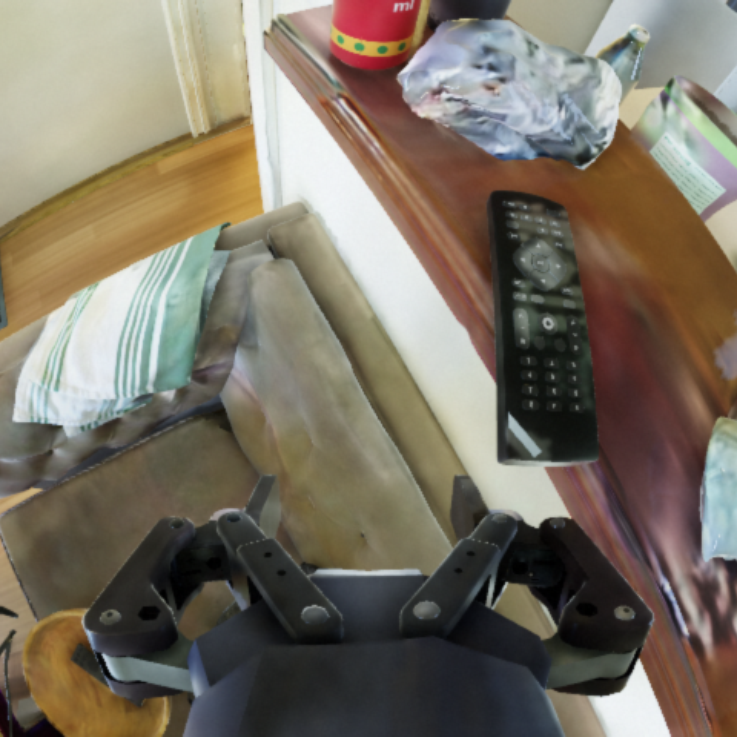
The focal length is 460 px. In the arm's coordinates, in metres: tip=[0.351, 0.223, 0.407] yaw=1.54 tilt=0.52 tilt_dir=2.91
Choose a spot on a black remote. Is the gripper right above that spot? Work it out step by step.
Black remote: pixel (559, 375)
Going straight down, the gripper lands at: (325, 505)
Error right in the image ~ 0.099 m
Error up in the image ~ 0.054 m
Image right, in the arm's axes = (cos(yaw), sin(yaw)) = (cos(1.54), sin(1.54)) = (0.031, 1.000)
Image up, in the arm's axes = (-sin(yaw), cos(yaw)) = (-1.000, 0.031)
Move = error right * image right + error up * image up = 0.099 * (0.031, 1.000) + 0.054 * (-1.000, 0.031) = (-0.051, 0.101) m
New position = tip + move = (0.351, 0.223) + (-0.051, 0.101) = (0.300, 0.324) m
Distance to move = sqrt((-0.051)**2 + 0.101**2) = 0.113 m
Lined up (within 0.02 m)? 0.113 >= 0.02, so no
